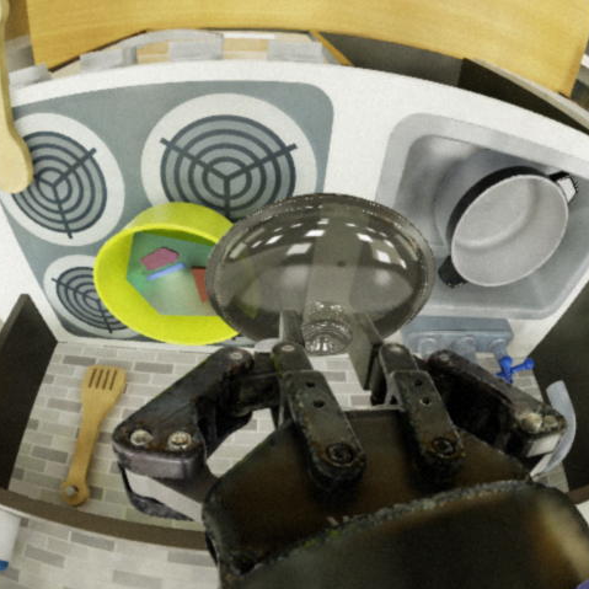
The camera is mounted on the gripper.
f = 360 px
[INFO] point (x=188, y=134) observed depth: 202 mm.
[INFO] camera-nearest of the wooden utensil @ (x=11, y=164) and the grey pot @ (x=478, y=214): The wooden utensil.
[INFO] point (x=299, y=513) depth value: 63 mm.
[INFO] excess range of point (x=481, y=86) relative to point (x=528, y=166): 242 mm.
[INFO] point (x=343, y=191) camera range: 237 mm.
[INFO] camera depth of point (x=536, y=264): 304 mm.
